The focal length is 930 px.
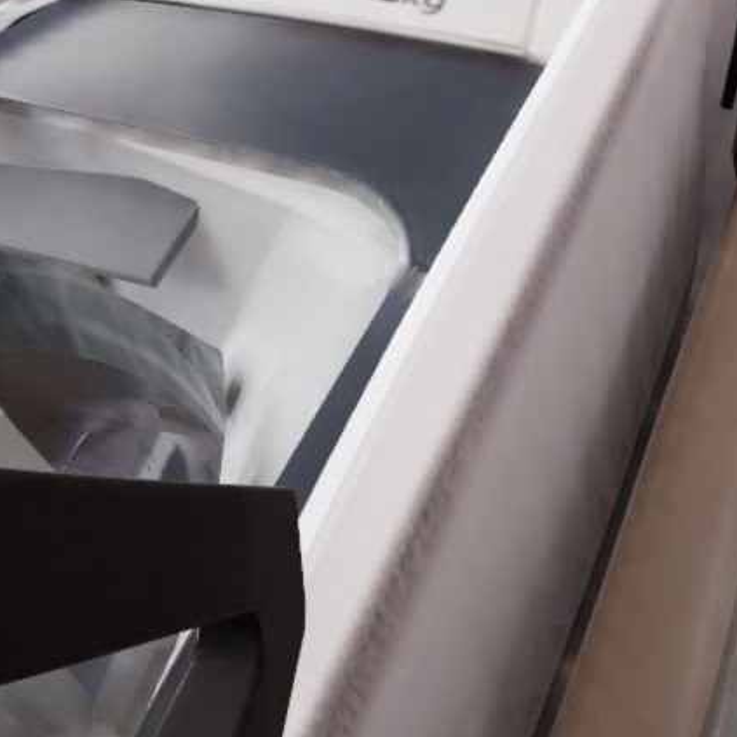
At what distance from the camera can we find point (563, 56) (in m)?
0.200

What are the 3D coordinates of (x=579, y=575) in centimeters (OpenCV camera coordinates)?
(5.9, 6.1, 25.9)

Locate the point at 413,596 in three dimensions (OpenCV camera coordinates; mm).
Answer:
(7, 38, 150)

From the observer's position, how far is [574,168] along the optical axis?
0.188 m

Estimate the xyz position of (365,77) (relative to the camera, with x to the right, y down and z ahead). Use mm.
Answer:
(-2, -89, 277)

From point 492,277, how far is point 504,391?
0.021 metres

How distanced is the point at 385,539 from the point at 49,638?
0.343 ft

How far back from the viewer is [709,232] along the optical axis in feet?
1.755

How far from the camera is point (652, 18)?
0.221m

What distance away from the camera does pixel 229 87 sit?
0.283 meters

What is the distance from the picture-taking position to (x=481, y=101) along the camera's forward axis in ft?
0.861

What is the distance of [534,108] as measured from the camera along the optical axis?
0.625 ft

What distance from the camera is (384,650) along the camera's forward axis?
14.4 centimetres

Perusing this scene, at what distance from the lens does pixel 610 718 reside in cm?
18.0
